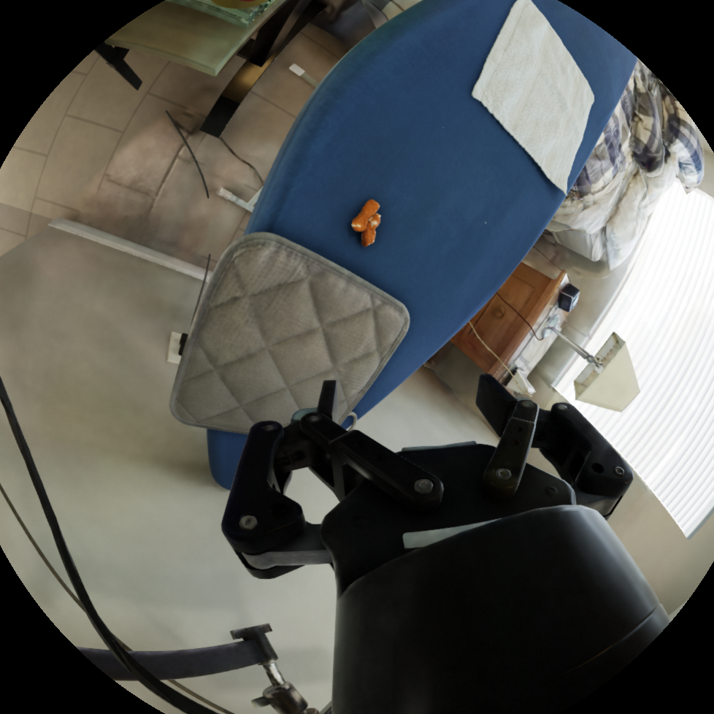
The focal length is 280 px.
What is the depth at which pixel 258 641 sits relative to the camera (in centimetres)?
14.2

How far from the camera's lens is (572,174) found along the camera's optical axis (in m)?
0.280

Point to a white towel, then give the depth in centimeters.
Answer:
(555, 116), 20.3 centimeters

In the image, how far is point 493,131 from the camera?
8.05 inches

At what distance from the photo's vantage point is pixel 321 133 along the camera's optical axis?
165 millimetres

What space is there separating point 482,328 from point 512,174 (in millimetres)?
1108

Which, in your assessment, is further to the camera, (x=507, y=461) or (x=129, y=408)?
(x=129, y=408)

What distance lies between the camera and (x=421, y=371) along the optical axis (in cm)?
165.6

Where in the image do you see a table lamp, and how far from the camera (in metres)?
(599, 388), 0.793 metres

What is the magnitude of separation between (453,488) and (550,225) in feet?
4.486

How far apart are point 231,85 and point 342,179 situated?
804mm

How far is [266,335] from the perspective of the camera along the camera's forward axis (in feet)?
0.775

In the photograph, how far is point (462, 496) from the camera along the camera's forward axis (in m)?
0.073

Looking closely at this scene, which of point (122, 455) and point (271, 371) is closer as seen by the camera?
point (271, 371)

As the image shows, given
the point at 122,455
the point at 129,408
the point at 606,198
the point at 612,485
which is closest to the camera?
the point at 612,485

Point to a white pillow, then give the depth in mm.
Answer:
(626, 221), 699 mm

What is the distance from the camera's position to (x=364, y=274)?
0.255 meters

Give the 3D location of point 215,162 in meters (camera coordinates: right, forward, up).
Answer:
(-0.503, 0.735, 0.684)

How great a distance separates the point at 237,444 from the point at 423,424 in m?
0.822

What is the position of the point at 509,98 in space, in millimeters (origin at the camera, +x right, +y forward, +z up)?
(162, 178, 278)
